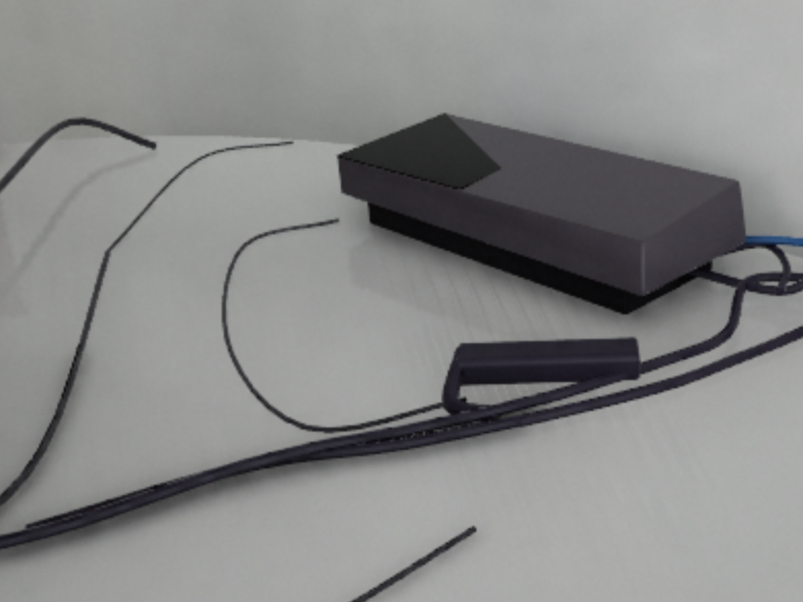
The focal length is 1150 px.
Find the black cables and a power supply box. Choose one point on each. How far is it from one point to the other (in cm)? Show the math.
Black cables: at (440, 436), depth ≈ 54.9 cm
Power supply box: at (559, 210), depth ≈ 69.0 cm
Difference across the image ≈ 12.0 cm
Depth difference = 69.0 - 54.9 = 14.1 cm
Distance = sqrt(difference across the image^2 + depth difference^2) = sqrt(12.0^2 + 14.1^2) = 18.5 cm
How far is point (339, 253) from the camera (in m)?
0.759
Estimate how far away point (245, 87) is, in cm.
114.4
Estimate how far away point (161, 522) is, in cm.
50.3
